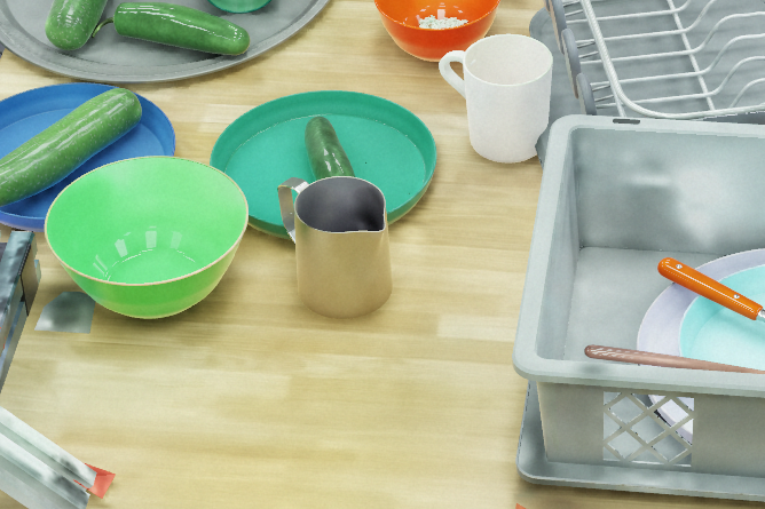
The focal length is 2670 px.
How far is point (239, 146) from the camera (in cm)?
221.8
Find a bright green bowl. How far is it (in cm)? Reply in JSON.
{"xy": [148, 265], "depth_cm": 210.6}
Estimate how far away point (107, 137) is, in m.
2.202
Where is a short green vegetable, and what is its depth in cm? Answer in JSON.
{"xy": [137, 25], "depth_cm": 232.4}
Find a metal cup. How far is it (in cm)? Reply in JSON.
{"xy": [338, 230], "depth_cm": 208.1}
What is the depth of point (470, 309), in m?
2.049
